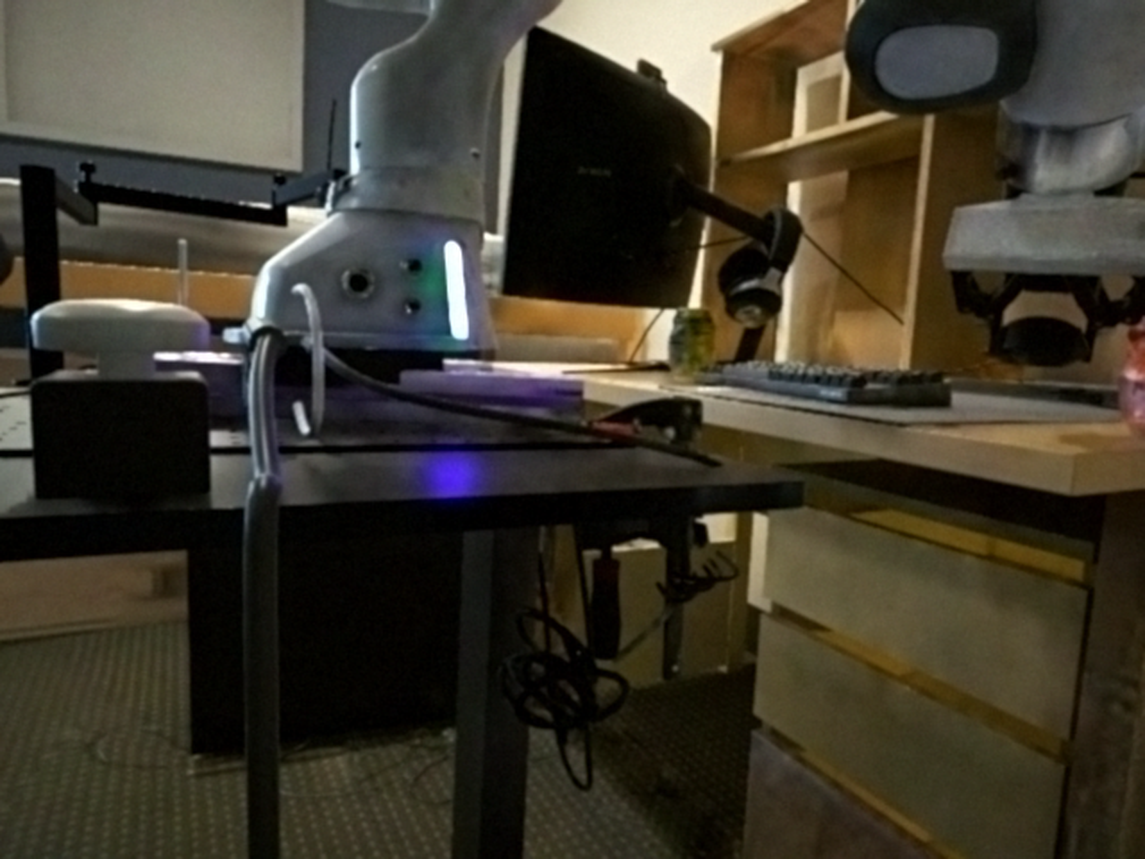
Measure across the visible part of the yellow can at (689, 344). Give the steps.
Real size ≈ 7.5 cm
Endpoints: (667, 344), (715, 344)
Size in the image = 715 - 667 = 48 px
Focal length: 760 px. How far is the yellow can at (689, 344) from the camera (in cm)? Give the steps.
Distance from the camera = focal length · real size / size in the image = 760 · 7.5 / 48 = 118.8 cm
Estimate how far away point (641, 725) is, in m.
1.68
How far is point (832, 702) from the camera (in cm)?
96.1
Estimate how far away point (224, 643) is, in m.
1.47
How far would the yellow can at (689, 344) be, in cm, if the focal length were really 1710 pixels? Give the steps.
Distance from the camera = focal length · real size / size in the image = 1710 · 7.5 / 48 = 267.2 cm
